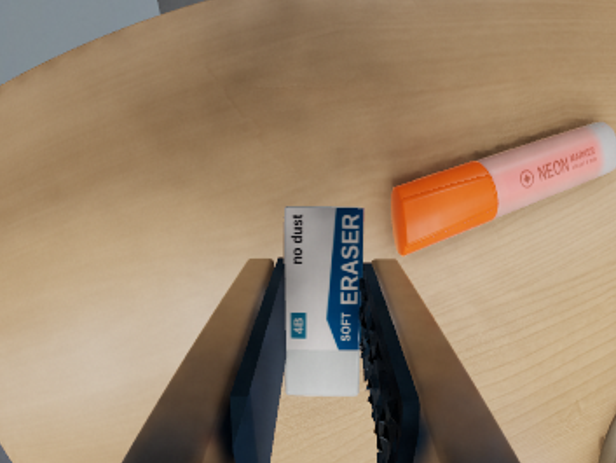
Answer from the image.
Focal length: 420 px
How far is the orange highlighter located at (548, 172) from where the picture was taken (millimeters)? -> ~149 mm.
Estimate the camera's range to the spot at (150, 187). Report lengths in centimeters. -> ~14.8 cm.
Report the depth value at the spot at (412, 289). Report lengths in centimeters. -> ~7.3 cm.
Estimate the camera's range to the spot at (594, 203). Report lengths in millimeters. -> ~169 mm.
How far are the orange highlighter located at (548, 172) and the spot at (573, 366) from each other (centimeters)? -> ~10.8 cm.
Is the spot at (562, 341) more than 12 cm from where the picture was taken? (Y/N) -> Y.
